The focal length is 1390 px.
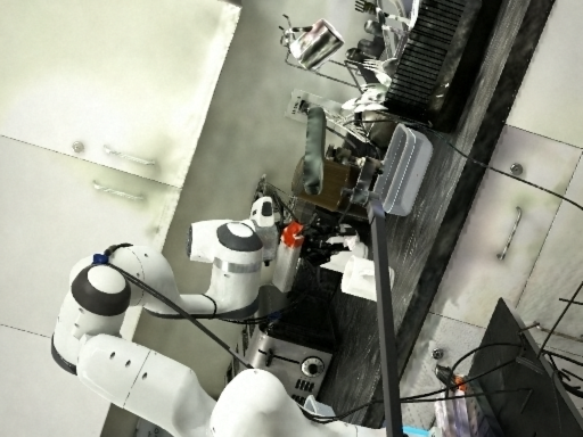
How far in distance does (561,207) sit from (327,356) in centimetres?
70.5

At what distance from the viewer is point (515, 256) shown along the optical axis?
2672mm

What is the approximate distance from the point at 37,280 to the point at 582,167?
1.142 meters

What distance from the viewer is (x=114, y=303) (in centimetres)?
236.0

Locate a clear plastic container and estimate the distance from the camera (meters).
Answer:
(403, 182), 2.821 meters

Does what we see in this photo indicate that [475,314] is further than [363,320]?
No

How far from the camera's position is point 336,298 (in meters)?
3.271

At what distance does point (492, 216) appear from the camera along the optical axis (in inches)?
103.90

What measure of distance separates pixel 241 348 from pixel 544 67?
1.053m

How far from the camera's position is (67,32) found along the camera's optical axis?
2.735 metres

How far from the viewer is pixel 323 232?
286.4 cm

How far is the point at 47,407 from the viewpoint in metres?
3.017

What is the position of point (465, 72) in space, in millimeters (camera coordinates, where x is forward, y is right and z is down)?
(2698, 337, -284)

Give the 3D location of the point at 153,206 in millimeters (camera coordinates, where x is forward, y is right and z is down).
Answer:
(2875, -286, -25)

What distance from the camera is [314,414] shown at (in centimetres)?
238.1

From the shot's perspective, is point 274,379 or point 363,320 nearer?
point 274,379

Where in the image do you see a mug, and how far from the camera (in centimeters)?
(311, 48), 275.4 centimeters

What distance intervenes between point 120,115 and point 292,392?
759 millimetres
